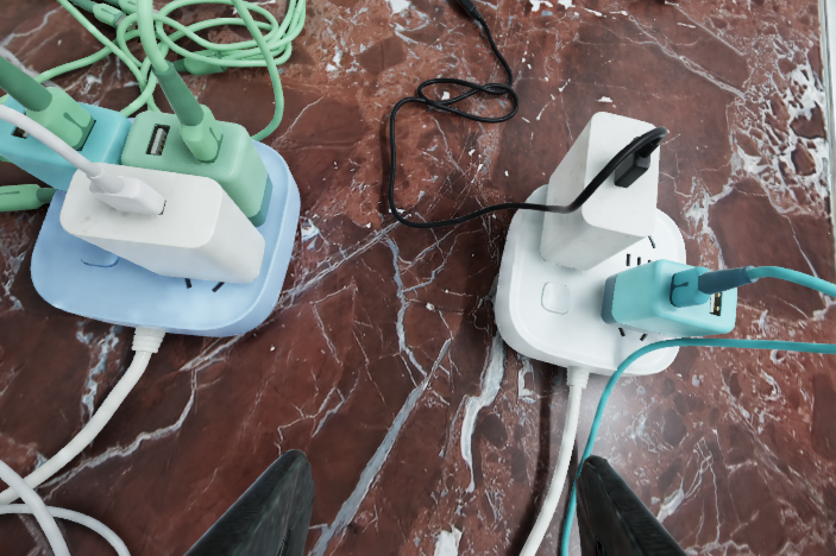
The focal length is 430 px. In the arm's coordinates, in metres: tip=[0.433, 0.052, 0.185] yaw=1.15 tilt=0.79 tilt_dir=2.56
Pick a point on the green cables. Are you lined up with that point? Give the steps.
Green cables: pixel (90, 6)
Spot straight below the gripper: (406, 424)
Offset right in the image ≈ -0.188 m
Offset up in the image ≈ 0.222 m
Image right, in the arm's axes = (cos(yaw), sin(yaw)) = (cos(1.15), sin(1.15)) = (0.408, 0.913)
Image up, in the arm's axes = (-sin(yaw), cos(yaw)) = (-0.913, 0.408)
Move = offset right × image right + offset up × image up = -0.188 × (0.408, 0.913) + 0.222 × (-0.913, 0.408) = (-0.279, -0.081) m
Goal = tip + move = (0.433, 0.052) + (-0.279, -0.081) = (0.154, -0.029) m
Distance to move = √((-0.279)² + (-0.081)²) = 0.291 m
Lined up (within 0.02 m)? 0.291 ≥ 0.02, so no
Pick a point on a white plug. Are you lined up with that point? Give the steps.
White plug: pixel (189, 238)
Spot straight below the gripper: (406, 424)
Offset right in the image ≈ -0.080 m
Offset up in the image ≈ 0.065 m
Image right, in the arm's axes = (cos(yaw), sin(yaw)) = (cos(1.15), sin(1.15)) = (0.408, 0.913)
Image up, in the arm's axes = (-sin(yaw), cos(yaw)) = (-0.913, 0.408)
Move = offset right × image right + offset up × image up = -0.080 × (0.408, 0.913) + 0.065 × (-0.913, 0.408) = (-0.092, -0.047) m
Goal = tip + move = (0.433, 0.052) + (-0.092, -0.047) = (0.341, 0.005) m
Distance to move = √((-0.092)² + (-0.047)²) = 0.103 m
Lined up (within 0.02 m)? 0.103 ≥ 0.02, so no
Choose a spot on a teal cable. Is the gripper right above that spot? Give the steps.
Teal cable: pixel (775, 272)
Spot straight below the gripper: (406, 424)
Offset right in the image ≈ 0.104 m
Offset up in the image ≈ 0.055 m
Image right, in the arm's axes = (cos(yaw), sin(yaw)) = (cos(1.15), sin(1.15)) = (0.408, 0.913)
Image up, in the arm's axes = (-sin(yaw), cos(yaw)) = (-0.913, 0.408)
Move = offset right × image right + offset up × image up = 0.104 × (0.408, 0.913) + 0.055 × (-0.913, 0.408) = (-0.008, 0.117) m
Goal = tip + move = (0.433, 0.052) + (-0.008, 0.117) = (0.425, 0.169) m
Distance to move = √((-0.008)² + 0.117²) = 0.117 m
Lined up (within 0.02 m)? 0.117 ≥ 0.02, so no
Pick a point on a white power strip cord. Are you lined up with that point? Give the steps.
White power strip cord: pixel (56, 462)
Spot straight below the gripper: (406, 424)
Offset right in the image ≈ -0.151 m
Offset up in the image ≈ -0.015 m
Image right, in the arm's axes = (cos(yaw), sin(yaw)) = (cos(1.15), sin(1.15)) = (0.408, 0.913)
Image up, in the arm's axes = (-sin(yaw), cos(yaw)) = (-0.913, 0.408)
Move = offset right × image right + offset up × image up = -0.151 × (0.408, 0.913) + (-0.015) × (-0.913, 0.408) = (-0.048, -0.144) m
Goal = tip + move = (0.433, 0.052) + (-0.048, -0.144) = (0.385, -0.092) m
Distance to move = √((-0.048)² + (-0.144)²) = 0.152 m
Lined up (within 0.02 m)? 0.152 ≥ 0.02, so no
